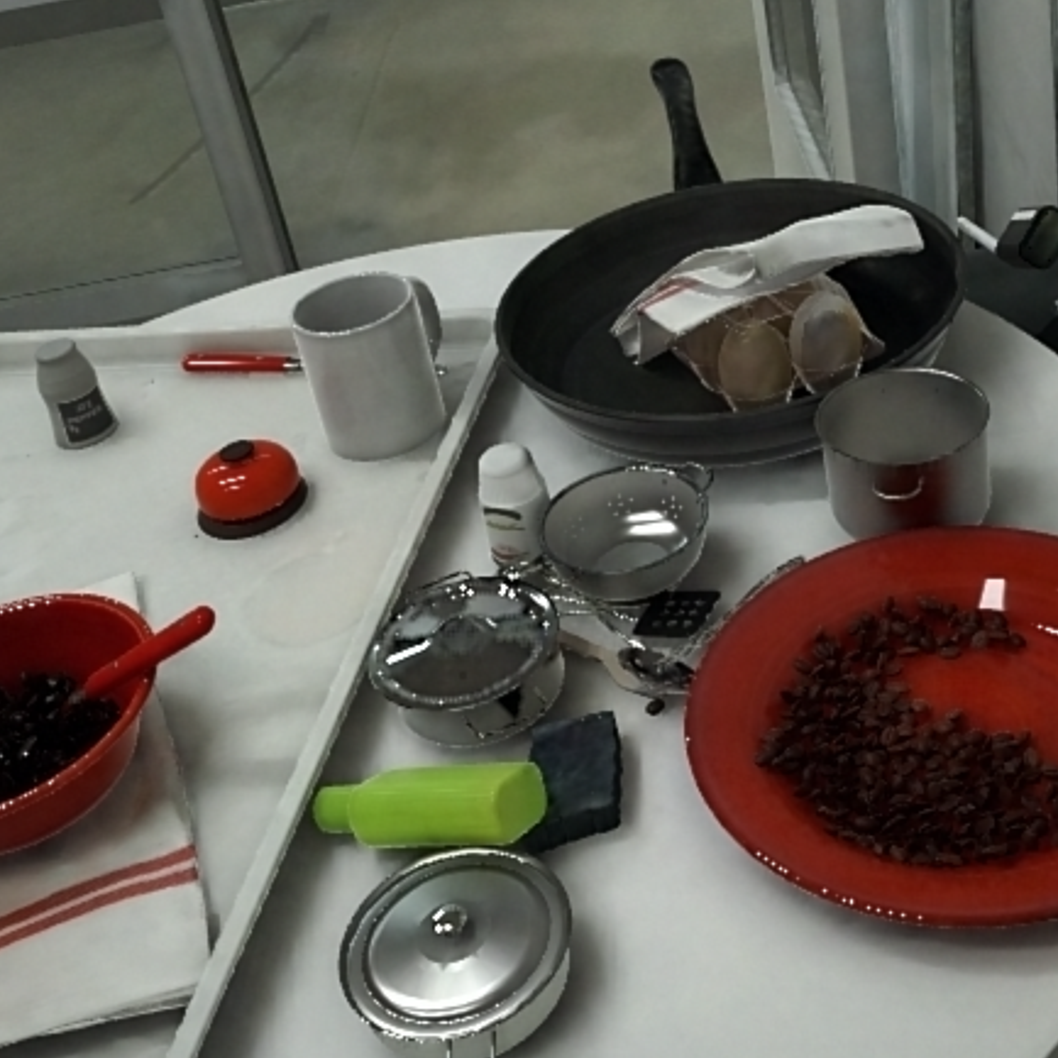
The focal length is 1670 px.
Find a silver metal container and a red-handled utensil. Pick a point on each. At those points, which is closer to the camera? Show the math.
Silver metal container: at (929, 448), depth ≈ 97.7 cm
Red-handled utensil: at (186, 634), depth ≈ 81.4 cm
Depths: 81.4 < 97.7
Closer to the camera: red-handled utensil
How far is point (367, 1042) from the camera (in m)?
0.703
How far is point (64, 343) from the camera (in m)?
1.140
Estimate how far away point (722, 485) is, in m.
1.004
